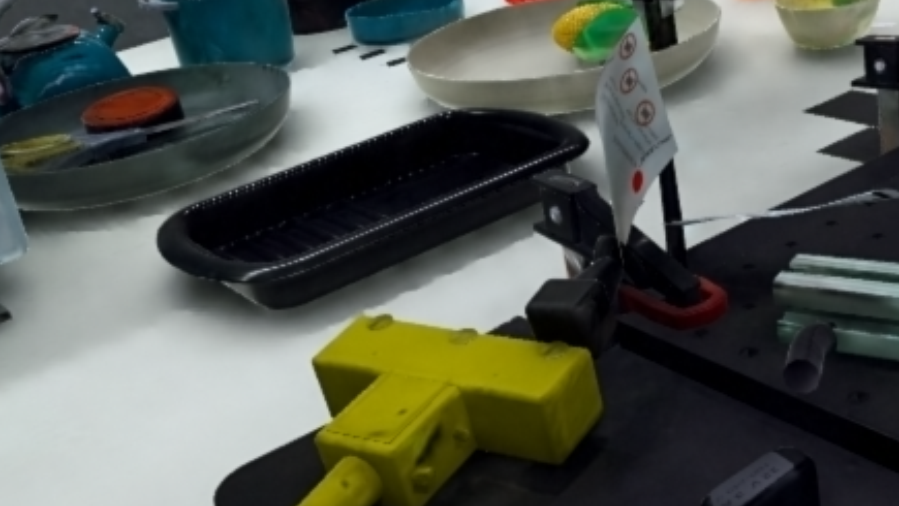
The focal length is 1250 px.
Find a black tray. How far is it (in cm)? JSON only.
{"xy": [273, 219], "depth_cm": 77.7}
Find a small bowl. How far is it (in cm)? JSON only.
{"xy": [854, 13], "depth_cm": 92.2}
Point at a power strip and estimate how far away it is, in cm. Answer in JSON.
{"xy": [432, 409], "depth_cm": 42.1}
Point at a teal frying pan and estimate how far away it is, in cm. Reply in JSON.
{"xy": [410, 23], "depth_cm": 116.7}
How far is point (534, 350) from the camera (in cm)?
43.9
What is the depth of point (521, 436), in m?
0.42
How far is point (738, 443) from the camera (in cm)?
42.3
